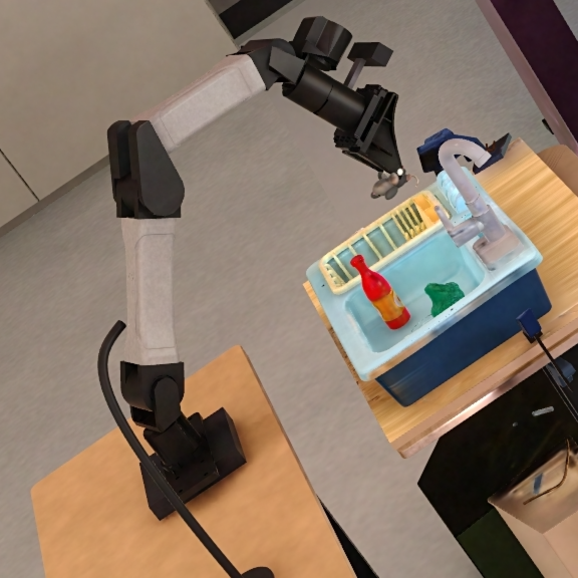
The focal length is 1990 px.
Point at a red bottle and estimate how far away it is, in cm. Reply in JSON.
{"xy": [395, 317], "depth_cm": 258.8}
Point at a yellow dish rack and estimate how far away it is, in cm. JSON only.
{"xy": [428, 201], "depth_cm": 273.1}
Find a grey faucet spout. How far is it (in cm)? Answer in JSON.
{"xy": [475, 205], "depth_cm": 247.2}
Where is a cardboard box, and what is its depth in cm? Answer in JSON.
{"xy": [559, 526], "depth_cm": 302.9}
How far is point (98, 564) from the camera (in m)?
2.656
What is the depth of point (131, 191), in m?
2.619
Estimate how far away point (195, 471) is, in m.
2.650
